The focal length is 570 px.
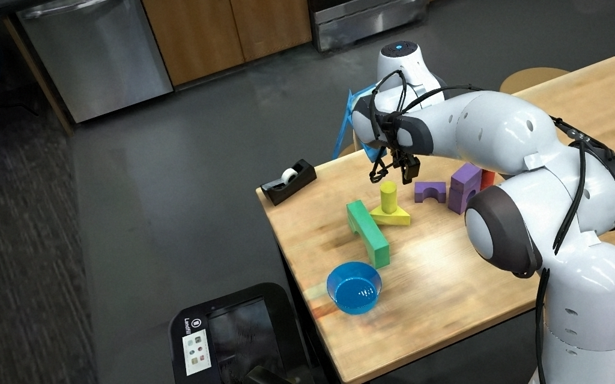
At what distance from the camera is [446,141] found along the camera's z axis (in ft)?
2.759

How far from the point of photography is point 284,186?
147.3 cm

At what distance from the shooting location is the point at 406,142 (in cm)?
90.7

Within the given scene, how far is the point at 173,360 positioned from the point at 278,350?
31.5cm

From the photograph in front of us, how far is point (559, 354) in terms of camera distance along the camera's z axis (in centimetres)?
71.9

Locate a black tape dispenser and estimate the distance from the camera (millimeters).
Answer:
(296, 179), 1491 millimeters

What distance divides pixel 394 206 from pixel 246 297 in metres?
0.690

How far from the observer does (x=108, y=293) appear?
2.597 m

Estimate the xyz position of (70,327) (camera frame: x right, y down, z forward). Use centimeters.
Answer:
(-103.3, 59.3, 249.7)

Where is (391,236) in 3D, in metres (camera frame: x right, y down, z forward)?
(0.203, 0.106, 1.379)

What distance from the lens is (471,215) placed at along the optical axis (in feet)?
2.344

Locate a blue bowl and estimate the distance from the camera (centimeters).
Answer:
[357,297], 127.0 centimeters

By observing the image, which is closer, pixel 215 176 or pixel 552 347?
pixel 552 347

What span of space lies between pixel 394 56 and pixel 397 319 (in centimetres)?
55.3

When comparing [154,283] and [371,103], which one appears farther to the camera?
[154,283]

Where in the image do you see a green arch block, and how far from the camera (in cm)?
(380,244), 127.2 cm

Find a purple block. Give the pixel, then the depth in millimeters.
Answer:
(468, 171), 1336 millimeters

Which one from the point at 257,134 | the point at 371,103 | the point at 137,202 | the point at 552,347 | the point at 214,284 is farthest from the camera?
the point at 257,134

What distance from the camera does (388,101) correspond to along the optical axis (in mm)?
1016

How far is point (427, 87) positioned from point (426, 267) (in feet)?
1.506

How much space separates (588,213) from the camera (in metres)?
0.682
